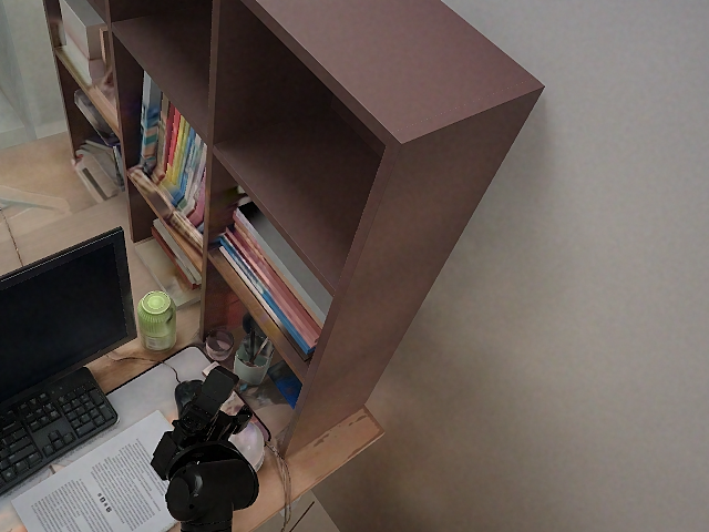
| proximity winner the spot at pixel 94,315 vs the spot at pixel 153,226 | the spot at pixel 94,315 |
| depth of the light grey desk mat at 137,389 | 1.300 meters |
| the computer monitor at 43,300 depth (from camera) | 1.027 meters |
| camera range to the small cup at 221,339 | 1.403 meters |
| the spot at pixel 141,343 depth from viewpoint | 1.359 meters |
